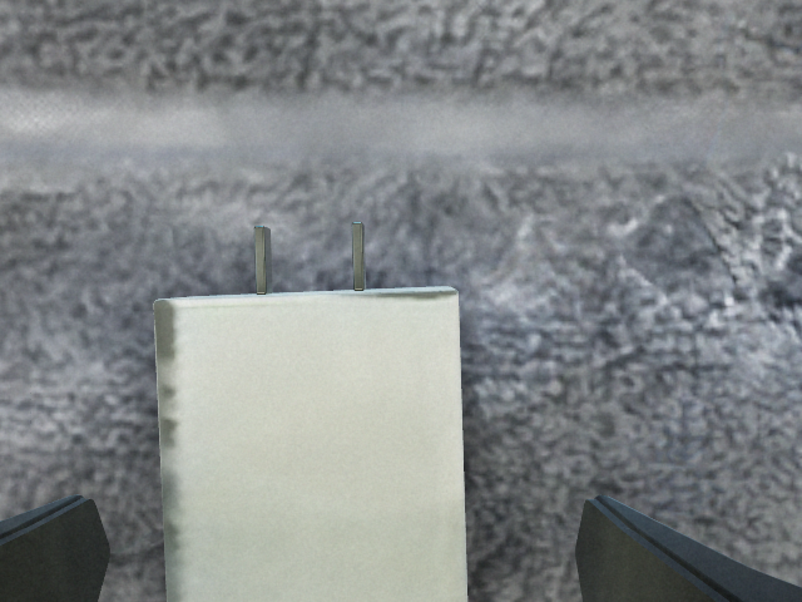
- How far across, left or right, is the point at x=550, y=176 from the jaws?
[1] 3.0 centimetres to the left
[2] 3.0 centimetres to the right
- 2
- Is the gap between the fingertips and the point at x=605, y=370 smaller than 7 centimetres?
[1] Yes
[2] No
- 1
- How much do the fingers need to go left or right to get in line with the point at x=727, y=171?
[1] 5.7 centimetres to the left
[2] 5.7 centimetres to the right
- 2
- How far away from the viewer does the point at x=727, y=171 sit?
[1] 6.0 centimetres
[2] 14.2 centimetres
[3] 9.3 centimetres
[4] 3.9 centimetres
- 2
